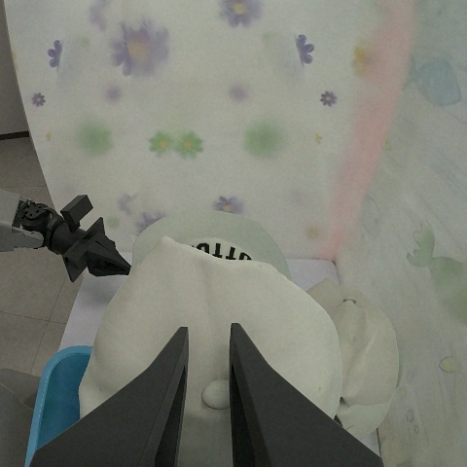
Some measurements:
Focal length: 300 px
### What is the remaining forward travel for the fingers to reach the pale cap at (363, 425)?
Approximately 1.6in

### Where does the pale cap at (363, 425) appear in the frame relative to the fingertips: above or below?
Below

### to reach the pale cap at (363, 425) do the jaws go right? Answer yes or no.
Yes

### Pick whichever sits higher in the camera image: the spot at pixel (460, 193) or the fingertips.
The spot at pixel (460, 193)

